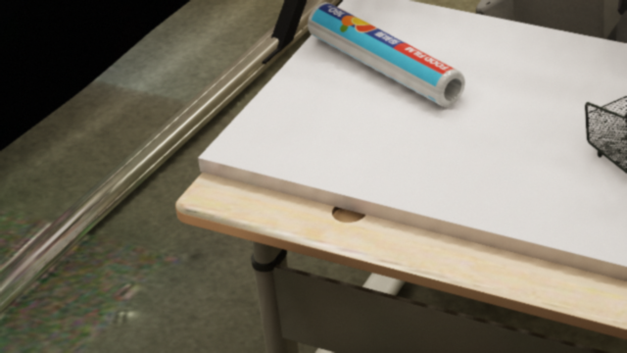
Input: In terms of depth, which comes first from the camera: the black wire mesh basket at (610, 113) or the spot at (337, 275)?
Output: Of the black wire mesh basket at (610, 113) and the spot at (337, 275), the camera is closer to the black wire mesh basket at (610, 113).
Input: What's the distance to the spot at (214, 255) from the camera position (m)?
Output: From the viewpoint of this photo, the spot at (214, 255) is 3.37 m away.
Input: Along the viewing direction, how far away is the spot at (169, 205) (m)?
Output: Looking through the camera, the spot at (169, 205) is about 3.51 m away.
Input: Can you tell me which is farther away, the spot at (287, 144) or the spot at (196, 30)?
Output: Given the spot at (287, 144) and the spot at (196, 30), the farther one from the lens is the spot at (196, 30).
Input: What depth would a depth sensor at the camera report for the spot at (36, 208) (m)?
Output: The spot at (36, 208) appears at a camera distance of 3.54 m.
